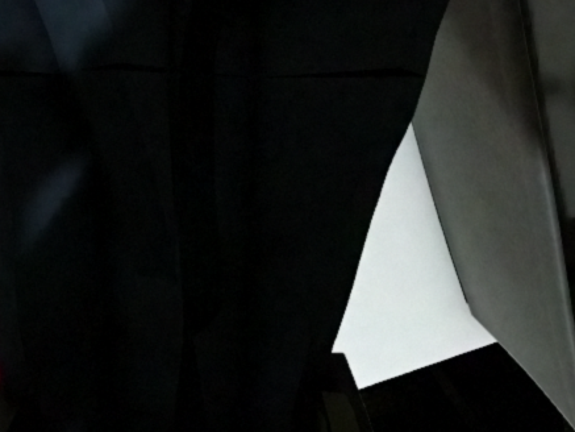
Along the viewing direction, how far away is the point at (7,351)? I need it in m.
0.093 meters.

please estimate depth for the point at (129,397)
I need it in m.
0.101 meters.

Say the depth of the point at (313,265). I need it in m.
0.100 meters.

Please tell me the depth of the point at (326,206) as seen from the camera. I need it in m.
0.099 meters.

ok so the point at (440,221) and the point at (434,113), which one is further away from the camera in this shot
The point at (440,221).

the depth at the point at (150,250)? I need it in m.
0.095 meters.

